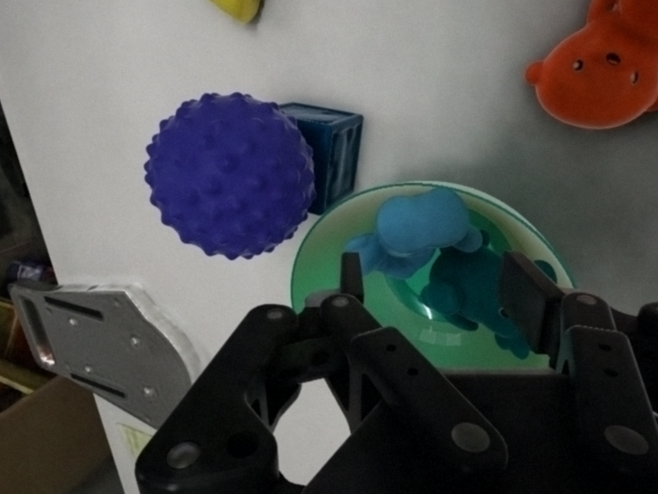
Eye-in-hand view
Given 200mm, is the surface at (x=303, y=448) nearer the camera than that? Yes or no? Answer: No
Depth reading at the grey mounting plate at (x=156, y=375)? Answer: 458mm
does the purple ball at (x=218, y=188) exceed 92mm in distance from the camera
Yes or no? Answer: Yes
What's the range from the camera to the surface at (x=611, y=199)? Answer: 235mm
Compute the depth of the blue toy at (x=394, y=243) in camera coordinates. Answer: 201mm
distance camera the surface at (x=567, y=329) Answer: 106mm
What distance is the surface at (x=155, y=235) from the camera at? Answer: 402mm
